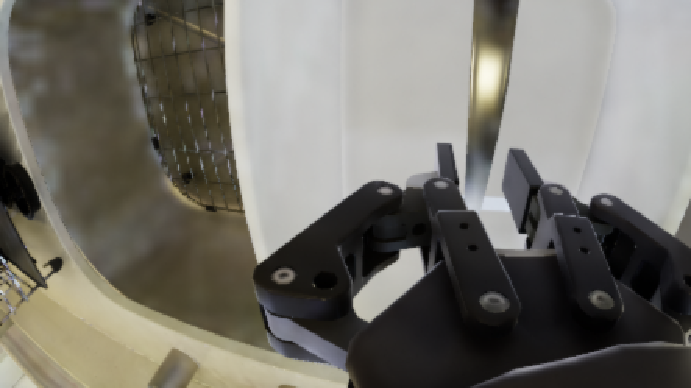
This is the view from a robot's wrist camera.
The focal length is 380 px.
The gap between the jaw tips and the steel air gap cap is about 16.8 inches.
